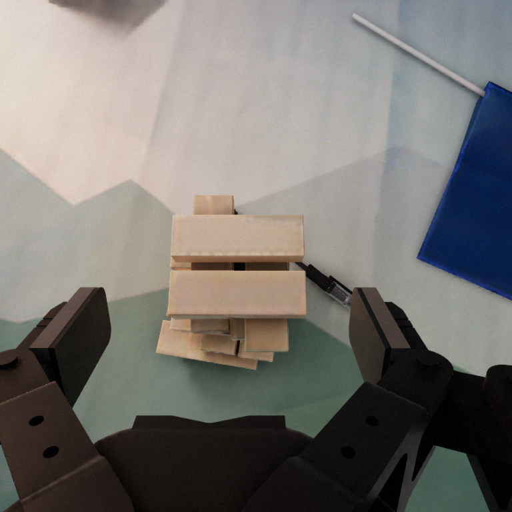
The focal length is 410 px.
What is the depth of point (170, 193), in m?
0.366
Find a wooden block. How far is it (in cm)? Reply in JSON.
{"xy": [218, 231], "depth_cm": 23.2}
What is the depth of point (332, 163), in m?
0.375
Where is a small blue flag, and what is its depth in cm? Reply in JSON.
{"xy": [465, 242], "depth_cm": 35.3}
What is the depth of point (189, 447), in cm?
7.7
